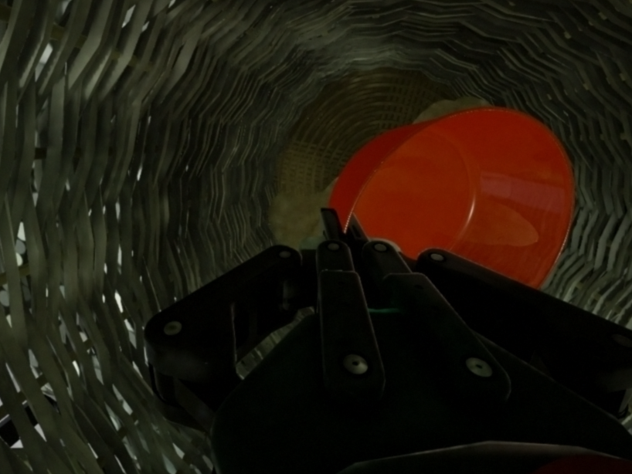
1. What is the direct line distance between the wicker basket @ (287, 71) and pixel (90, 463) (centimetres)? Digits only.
18.5
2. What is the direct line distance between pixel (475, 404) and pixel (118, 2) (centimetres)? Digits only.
11.8
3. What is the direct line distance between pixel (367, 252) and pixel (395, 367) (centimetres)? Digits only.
4.8
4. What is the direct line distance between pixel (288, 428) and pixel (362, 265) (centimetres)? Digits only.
7.1
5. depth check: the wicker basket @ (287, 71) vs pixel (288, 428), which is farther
wicker basket @ (287, 71)
